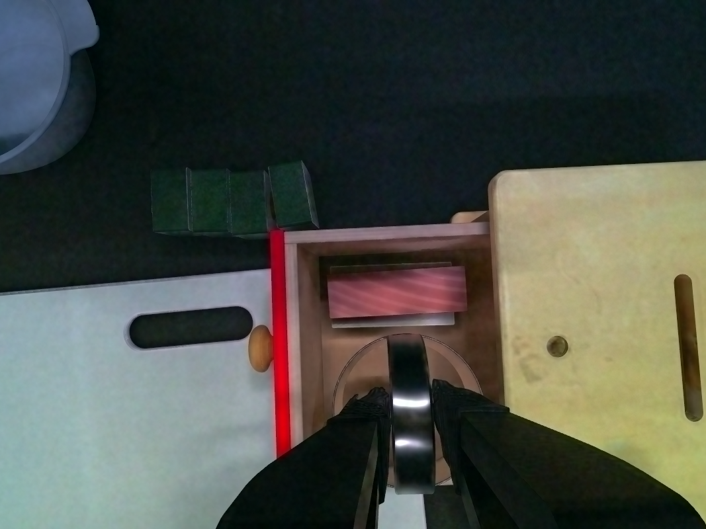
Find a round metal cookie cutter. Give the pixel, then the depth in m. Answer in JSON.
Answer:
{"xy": [421, 465], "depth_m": 0.131}

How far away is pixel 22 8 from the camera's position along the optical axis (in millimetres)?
296

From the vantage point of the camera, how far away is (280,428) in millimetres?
200

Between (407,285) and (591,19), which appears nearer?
(407,285)

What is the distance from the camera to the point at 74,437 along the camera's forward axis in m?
0.295

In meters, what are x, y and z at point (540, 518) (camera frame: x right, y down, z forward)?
(0.027, 0.037, 0.066)

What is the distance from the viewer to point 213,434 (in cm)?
29.3

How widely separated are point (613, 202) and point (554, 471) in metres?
0.148

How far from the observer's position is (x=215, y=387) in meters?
0.294

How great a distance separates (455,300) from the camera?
249 millimetres

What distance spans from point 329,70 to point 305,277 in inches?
6.21

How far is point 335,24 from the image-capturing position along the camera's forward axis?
0.308m

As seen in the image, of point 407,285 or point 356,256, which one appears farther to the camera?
point 356,256

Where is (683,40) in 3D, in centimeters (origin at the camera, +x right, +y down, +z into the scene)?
(21.8, -14.7, 29.8)

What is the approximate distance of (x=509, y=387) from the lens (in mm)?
185

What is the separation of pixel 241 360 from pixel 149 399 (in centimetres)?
6.4

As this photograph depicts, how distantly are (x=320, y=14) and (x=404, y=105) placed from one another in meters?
0.084

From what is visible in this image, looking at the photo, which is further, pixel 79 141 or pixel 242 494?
pixel 79 141

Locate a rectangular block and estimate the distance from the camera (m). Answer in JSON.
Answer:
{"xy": [413, 284], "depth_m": 0.250}
